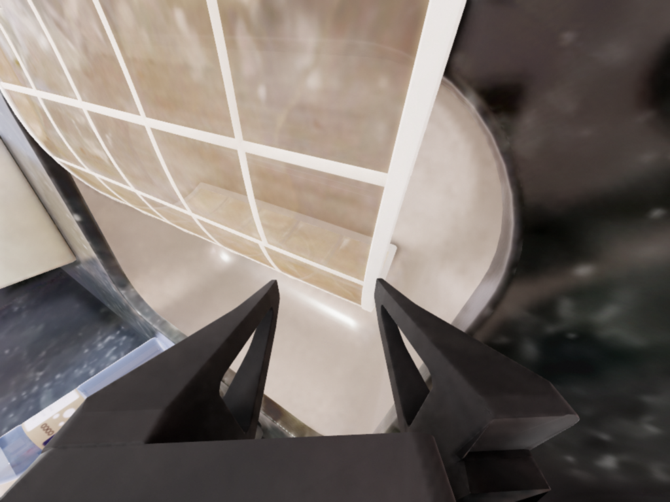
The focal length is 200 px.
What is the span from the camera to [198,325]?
383 mm

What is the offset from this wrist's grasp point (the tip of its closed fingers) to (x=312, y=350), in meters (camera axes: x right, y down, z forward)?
(-0.037, 0.160, 0.252)

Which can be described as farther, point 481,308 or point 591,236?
point 481,308

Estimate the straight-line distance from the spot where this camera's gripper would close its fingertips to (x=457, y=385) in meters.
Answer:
0.08

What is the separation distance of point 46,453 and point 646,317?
14.4cm

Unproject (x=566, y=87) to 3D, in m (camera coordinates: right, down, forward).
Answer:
(0.056, -0.039, 0.049)

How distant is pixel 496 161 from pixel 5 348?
0.81m

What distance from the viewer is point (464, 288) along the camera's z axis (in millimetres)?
119

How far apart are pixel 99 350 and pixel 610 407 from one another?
0.70 m

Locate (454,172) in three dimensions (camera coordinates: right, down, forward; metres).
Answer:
(0.083, -0.055, 0.141)

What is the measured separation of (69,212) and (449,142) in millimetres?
484

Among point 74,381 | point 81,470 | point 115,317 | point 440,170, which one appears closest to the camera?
point 81,470

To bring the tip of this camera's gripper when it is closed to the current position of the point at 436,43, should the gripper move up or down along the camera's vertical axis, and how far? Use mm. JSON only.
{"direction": "up", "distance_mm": 75}

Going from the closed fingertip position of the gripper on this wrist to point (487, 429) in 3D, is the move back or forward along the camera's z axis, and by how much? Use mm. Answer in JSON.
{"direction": "back", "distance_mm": 75}

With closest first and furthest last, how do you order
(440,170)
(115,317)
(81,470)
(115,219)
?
(81,470)
(440,170)
(115,219)
(115,317)

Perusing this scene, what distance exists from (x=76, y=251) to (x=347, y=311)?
531mm

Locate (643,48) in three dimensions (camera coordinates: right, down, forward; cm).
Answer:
(6.4, -4.2, 4.2)

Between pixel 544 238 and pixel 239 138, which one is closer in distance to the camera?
pixel 544 238

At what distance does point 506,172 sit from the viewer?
6.2 cm

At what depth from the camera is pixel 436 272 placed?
0.19 m

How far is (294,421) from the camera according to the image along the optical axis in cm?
28.5

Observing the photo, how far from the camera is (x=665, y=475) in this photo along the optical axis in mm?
77

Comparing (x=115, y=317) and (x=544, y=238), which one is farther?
(x=115, y=317)

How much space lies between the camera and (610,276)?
60 millimetres

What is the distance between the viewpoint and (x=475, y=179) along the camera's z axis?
124mm

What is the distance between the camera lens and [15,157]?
299 millimetres

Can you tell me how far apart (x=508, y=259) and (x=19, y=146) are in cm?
53.0
